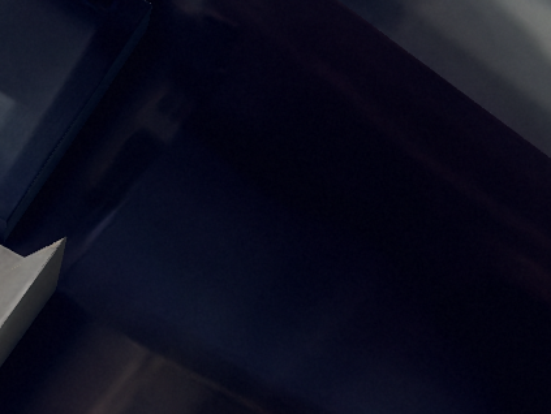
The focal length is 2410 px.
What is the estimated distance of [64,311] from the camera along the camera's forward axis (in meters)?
1.077

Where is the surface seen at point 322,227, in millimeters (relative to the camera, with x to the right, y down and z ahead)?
(22, 9, 1123)

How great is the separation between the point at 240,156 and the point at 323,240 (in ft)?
0.187

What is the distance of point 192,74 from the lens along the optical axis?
1153 millimetres

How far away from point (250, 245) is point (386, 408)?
99mm

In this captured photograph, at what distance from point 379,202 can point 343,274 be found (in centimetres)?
4.4

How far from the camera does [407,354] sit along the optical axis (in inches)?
43.18

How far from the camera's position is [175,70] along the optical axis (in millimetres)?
1152

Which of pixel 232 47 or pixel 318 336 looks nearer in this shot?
pixel 318 336

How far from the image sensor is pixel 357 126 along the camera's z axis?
1154 millimetres

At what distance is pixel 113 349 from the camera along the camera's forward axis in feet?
3.517

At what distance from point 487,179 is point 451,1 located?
3.75 inches

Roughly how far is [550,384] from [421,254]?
0.280 feet

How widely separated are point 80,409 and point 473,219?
0.215 meters

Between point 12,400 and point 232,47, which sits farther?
point 232,47

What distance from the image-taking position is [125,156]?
3.685 ft

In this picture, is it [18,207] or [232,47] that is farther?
[232,47]

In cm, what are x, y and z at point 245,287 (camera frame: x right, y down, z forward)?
(-1.4, 3.6, 110.0)

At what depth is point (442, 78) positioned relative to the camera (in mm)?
1177

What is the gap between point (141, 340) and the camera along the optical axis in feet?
3.532

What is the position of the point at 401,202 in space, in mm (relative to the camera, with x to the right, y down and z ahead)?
(60, -2, 1137)
